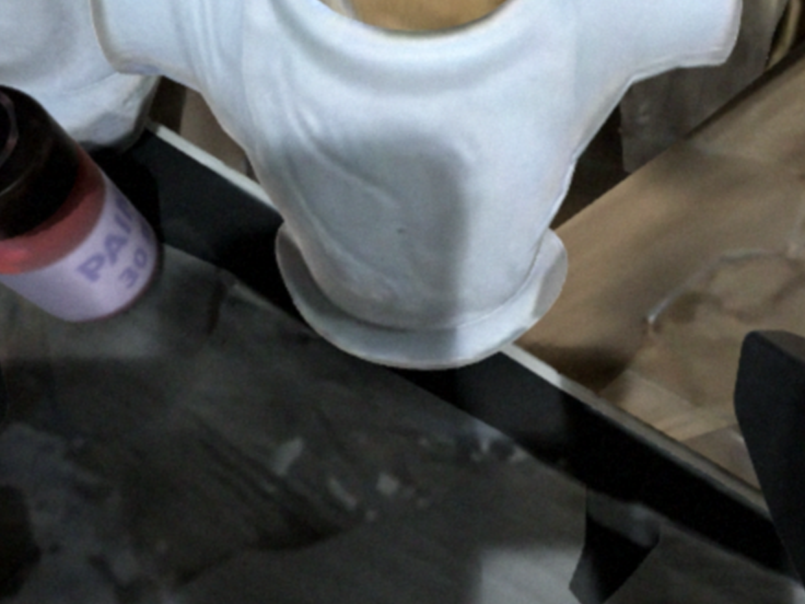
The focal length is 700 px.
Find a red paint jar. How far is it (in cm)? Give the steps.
Position in the image: (93, 264)
Opposite edges: (5, 283), (115, 186)
Apparent size = sqrt((115 - 5)^2 + (283 - 186)^2) = 147 px
True size ≈ 3.3 cm
Distance = focal length * true size / apparent size = 700 * 3.3 / 147 = 15.7 cm
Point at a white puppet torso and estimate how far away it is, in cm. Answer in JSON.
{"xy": [470, 116], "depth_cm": 10.4}
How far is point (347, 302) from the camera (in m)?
0.158
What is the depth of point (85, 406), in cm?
18.2
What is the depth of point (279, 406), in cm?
18.1
